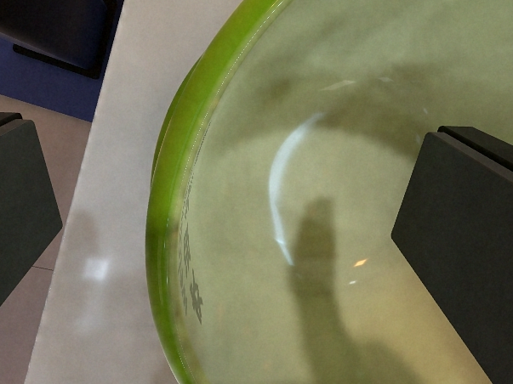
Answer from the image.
**Question:** How far away along the pointing direction is the surface at (389, 68) from the gripper fingertips?
**Answer:** approx. 0.040 m

**Question:** Relative to the hand, does the surface at (88, 228) fall on the left or right?
**Answer:** left

**Question:** Please estimate how far the surface at (187, 78) lies ahead of the gripper tips along its pointing axis.
**Answer:** approx. 0.014 m

**Question:** Give the two-axis move, ignoring depth, that centers the gripper on the surface at (187, 78).
**Answer:** left: 0.010 m, up: 0.019 m

**Question:** If the end effector travels 0.023 m straight along where it's pointed, does it stop short of the surface at (88, 228)? (yes/no)
**Answer:** yes

